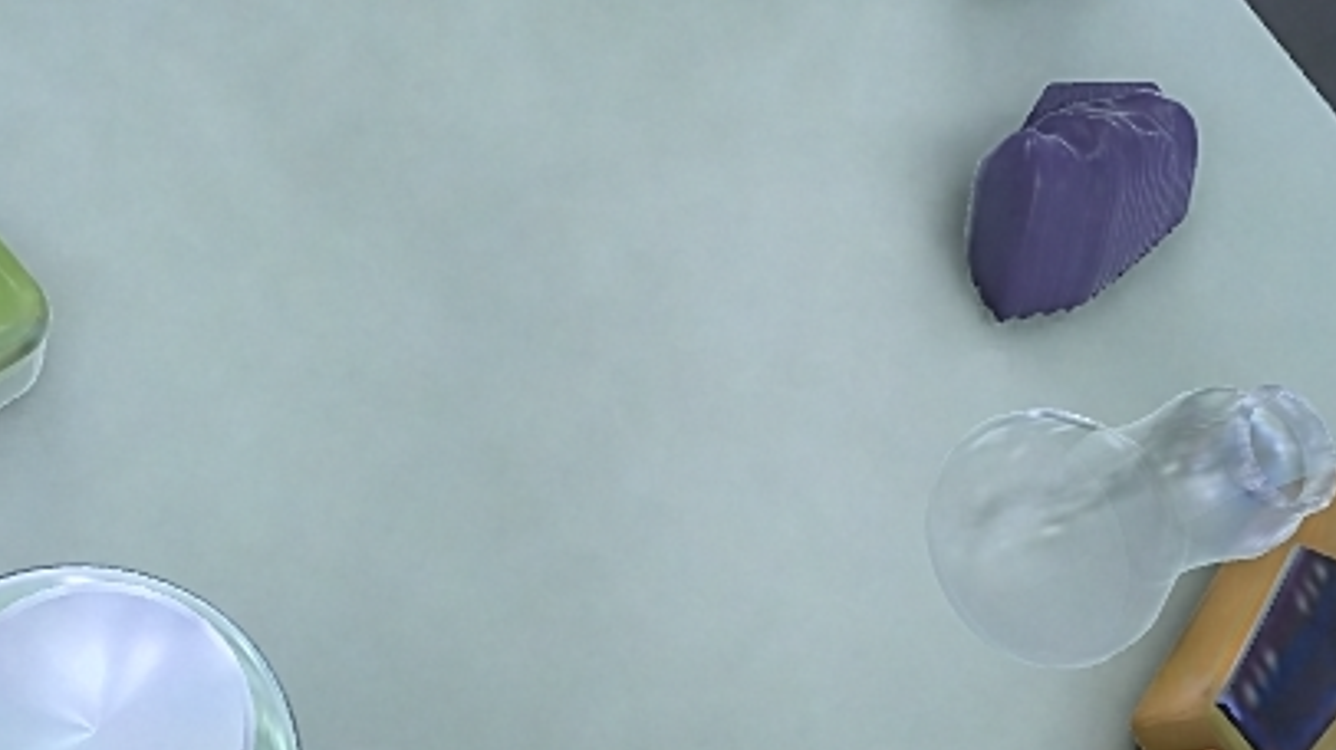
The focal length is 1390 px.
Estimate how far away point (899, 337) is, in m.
0.460
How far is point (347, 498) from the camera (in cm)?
37.3
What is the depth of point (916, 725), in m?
0.420
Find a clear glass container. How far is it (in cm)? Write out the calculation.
Location: (1090, 514)
Endpoints: (928, 554), (1328, 503)
Apparent size = √((1328 - 928)² + (554 - 503)²) = 403 px
True size ≈ 11.3 cm
Distance = focal length × true size / apparent size = 1390 × 11.3 / 403 = 39.0 cm
